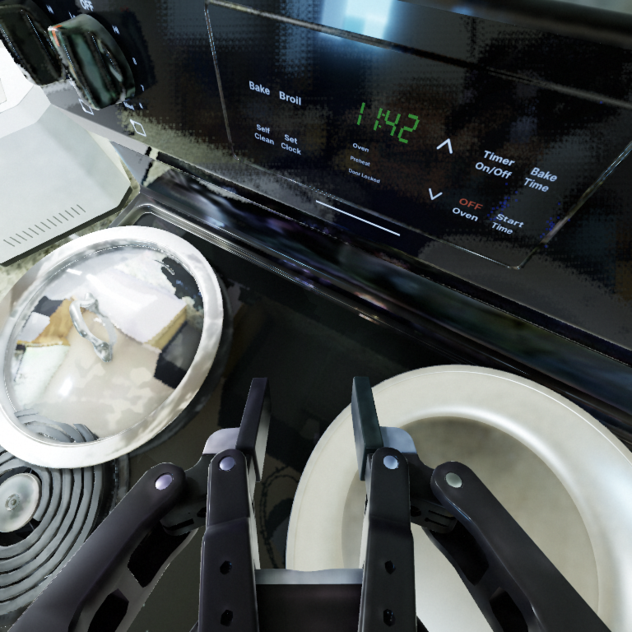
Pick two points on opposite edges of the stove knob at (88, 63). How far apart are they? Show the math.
Real size ≈ 4.5 cm
Opposite edges: (67, 74), (120, 48)
Size in pixels = √((120 - 67)² + (74 - 48)²) = 59 px
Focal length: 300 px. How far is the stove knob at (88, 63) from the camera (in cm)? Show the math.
Distance = focal length · real size / size in pixels = 300 · 4.5 / 59 = 22.9 cm
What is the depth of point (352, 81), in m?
0.166
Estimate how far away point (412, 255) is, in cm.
23.2
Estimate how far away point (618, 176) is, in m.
0.139
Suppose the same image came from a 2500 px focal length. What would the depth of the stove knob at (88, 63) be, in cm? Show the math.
Distance = focal length · real size / size in pixels = 2500 · 4.5 / 59 = 190.7 cm
